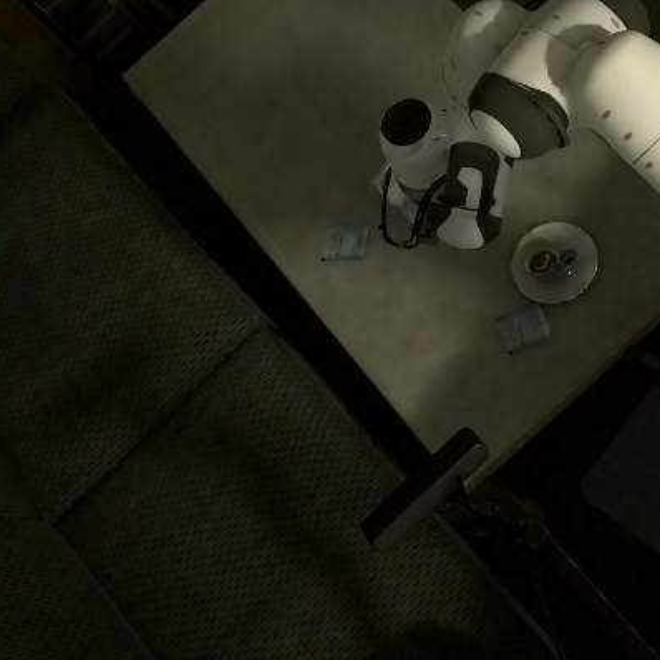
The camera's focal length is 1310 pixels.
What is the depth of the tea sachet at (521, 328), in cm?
212.9
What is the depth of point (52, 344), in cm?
241.0
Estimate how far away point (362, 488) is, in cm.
211.6
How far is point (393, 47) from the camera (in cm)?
238.8
